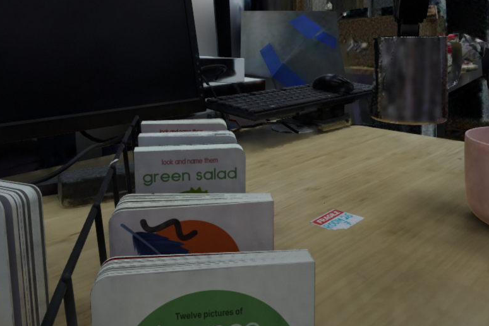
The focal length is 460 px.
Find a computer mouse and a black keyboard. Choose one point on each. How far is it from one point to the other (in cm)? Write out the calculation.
Computer mouse: at (342, 86), depth ≈ 92.5 cm
Black keyboard: at (270, 108), depth ≈ 76.6 cm
Gap across the image ≈ 16.3 cm
Depth gap = 92.5 − 76.6 = 15.9 cm
Distance = √(gap across the image² + depth gap²) = √(16.3² + 15.9²) = 22.8 cm
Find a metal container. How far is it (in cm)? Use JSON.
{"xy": [423, 96], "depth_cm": 43.6}
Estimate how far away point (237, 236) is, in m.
0.253
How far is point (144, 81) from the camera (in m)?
0.678
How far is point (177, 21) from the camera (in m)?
0.730
